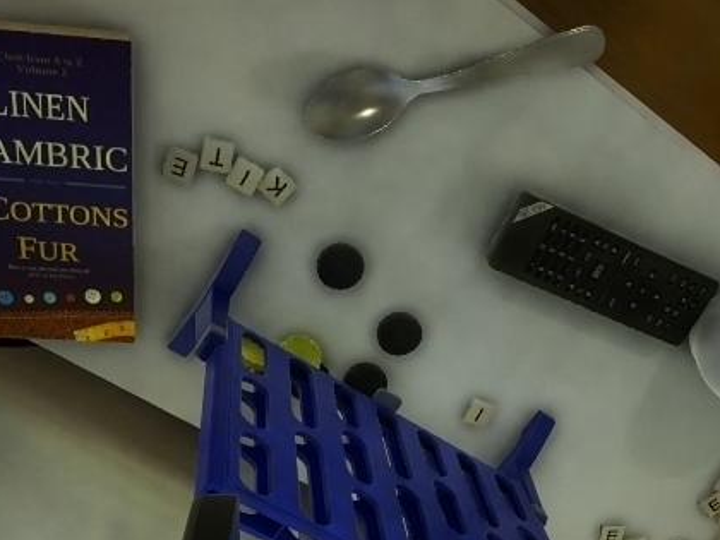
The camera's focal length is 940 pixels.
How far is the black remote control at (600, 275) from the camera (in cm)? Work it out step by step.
True span ≈ 5.6 cm
Opposite edges: (585, 308), (620, 233)
Span in pixels = √((620 - 585)² + (308 - 233)²) = 83 px
Depth = focal length × true span / span in pixels = 940 × 5.6 / 83 = 63.4 cm
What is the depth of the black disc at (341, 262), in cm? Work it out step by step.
True span ≈ 3.4 cm
Opposite edges: (341, 242), (341, 289)
Span in pixels = 289 - 242 = 47 px
Depth = focal length × true span / span in pixels = 940 × 3.4 / 47 = 68.0 cm
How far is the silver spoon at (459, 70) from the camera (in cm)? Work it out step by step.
True span ≈ 19.1 cm
Opposite edges: (307, 120), (596, 26)
Span in pixels = √((596 - 307)² + (120 - 26)²) = 304 px
Depth = focal length × true span / span in pixels = 940 × 19.1 / 304 = 59.1 cm
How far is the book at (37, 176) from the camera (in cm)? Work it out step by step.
True span ≈ 19.3 cm
Opposite edges: (36, 24), (39, 339)
Span in pixels = √((39 - 36)² + (339 - 24)²) = 315 px
Depth = focal length × true span / span in pixels = 940 × 19.3 / 315 = 57.6 cm
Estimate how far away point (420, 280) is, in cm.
65.9
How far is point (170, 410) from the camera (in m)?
0.686
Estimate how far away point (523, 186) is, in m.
0.634
